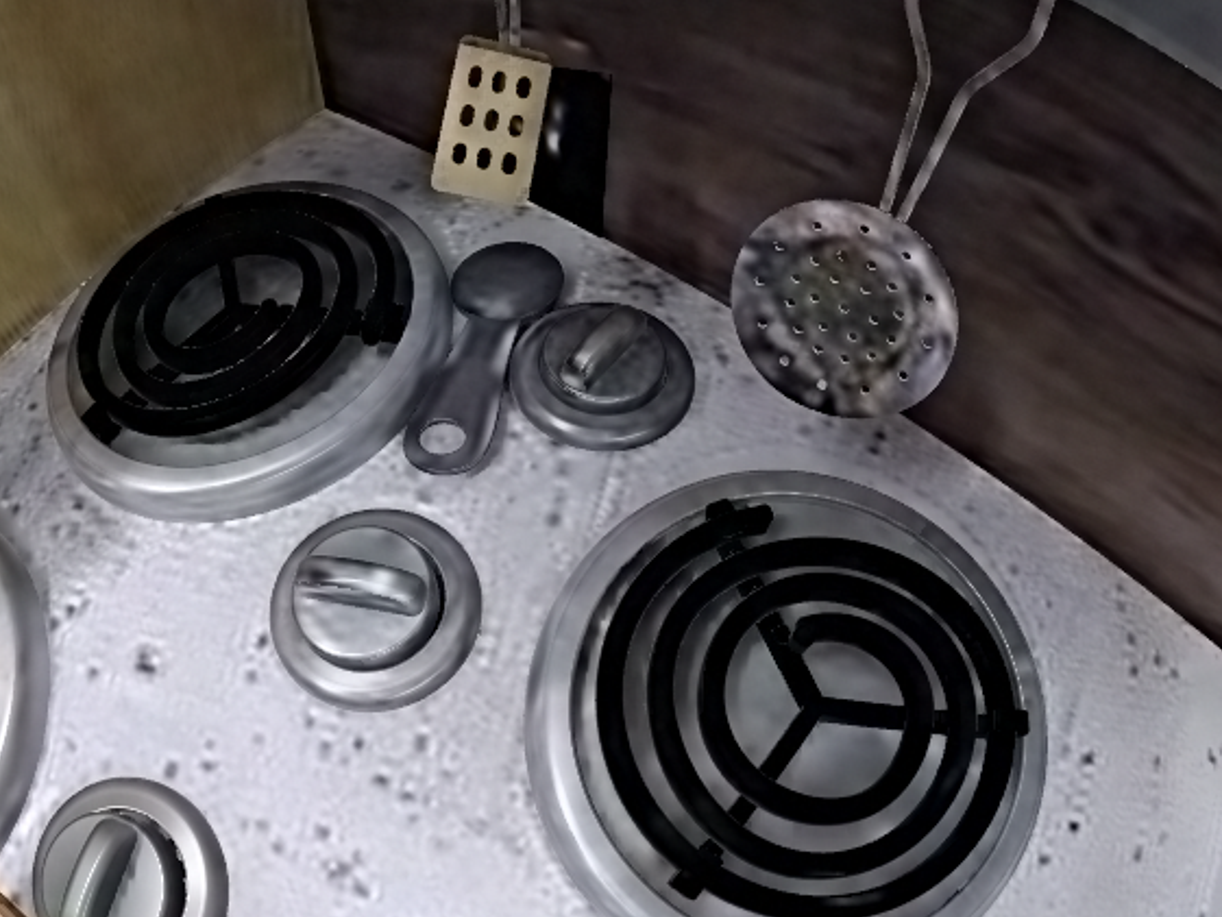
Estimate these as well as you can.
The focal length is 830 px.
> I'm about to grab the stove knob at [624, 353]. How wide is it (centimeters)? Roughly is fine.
Roughly 4 centimeters.
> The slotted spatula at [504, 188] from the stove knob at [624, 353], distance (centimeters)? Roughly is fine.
Estimated: 6 centimeters.
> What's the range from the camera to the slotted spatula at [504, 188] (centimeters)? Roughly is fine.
I'd say 18 centimeters.
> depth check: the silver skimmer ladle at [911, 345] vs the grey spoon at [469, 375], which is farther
The grey spoon is further.
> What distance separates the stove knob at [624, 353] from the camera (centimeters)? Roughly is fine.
Around 23 centimeters.
